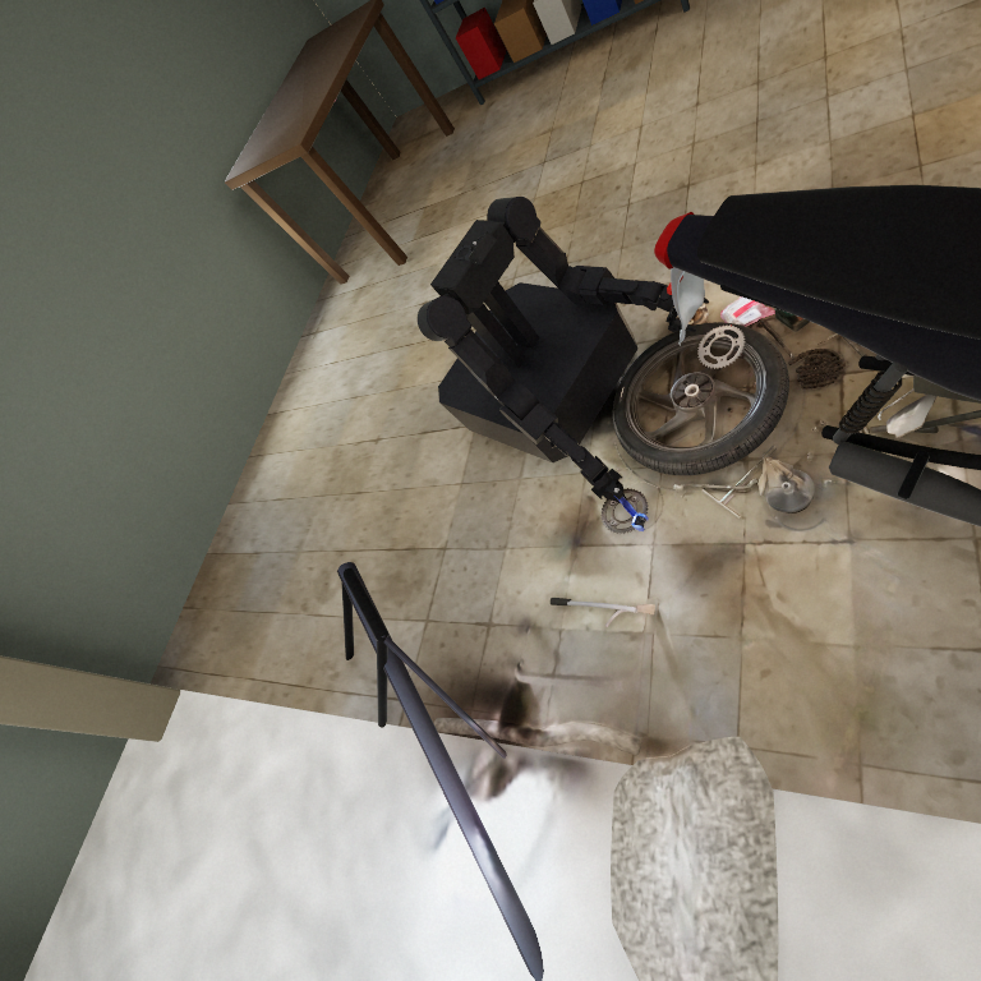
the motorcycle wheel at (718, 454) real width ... 0.59 m.
